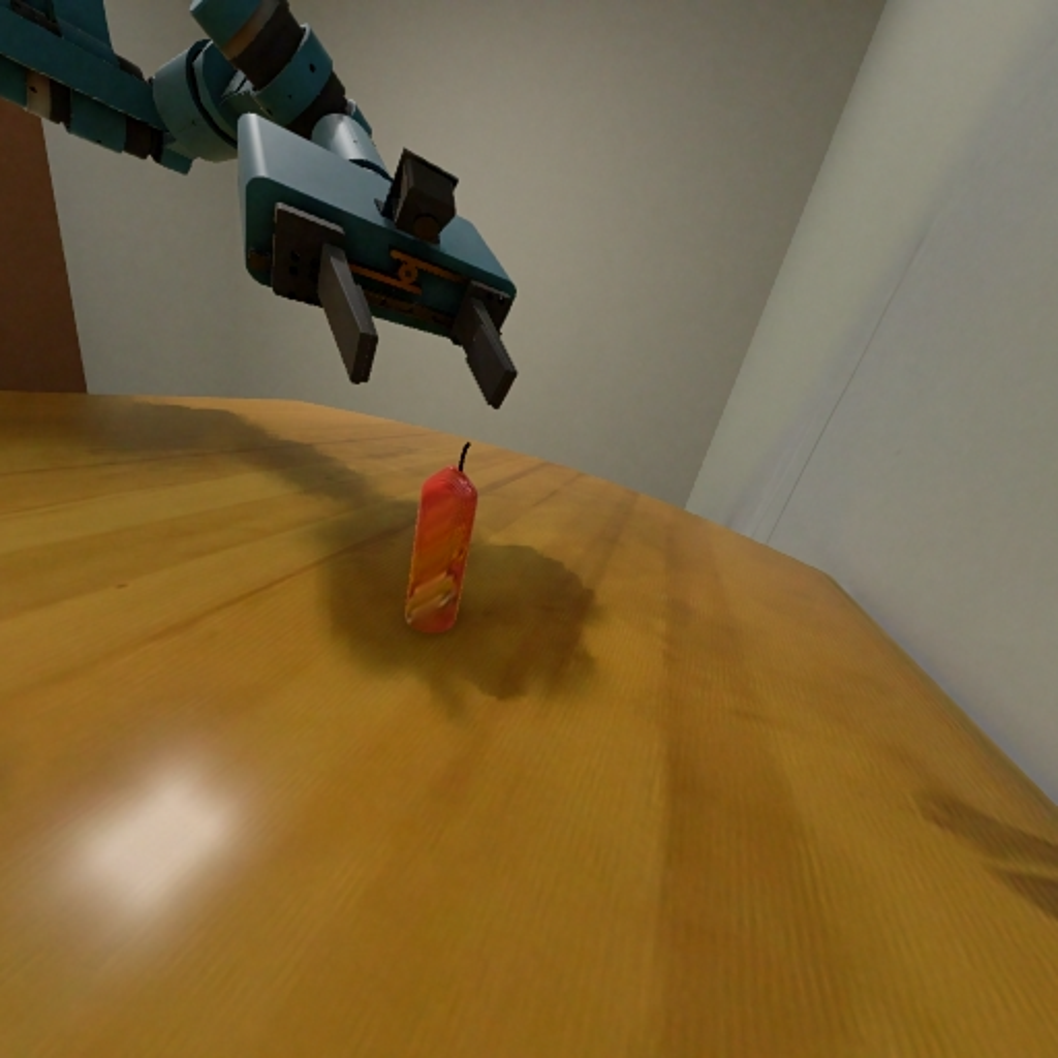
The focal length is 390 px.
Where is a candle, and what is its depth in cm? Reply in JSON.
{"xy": [451, 486], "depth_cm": 16.8}
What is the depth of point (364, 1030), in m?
0.078
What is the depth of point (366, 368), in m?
0.166
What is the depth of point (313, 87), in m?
0.276
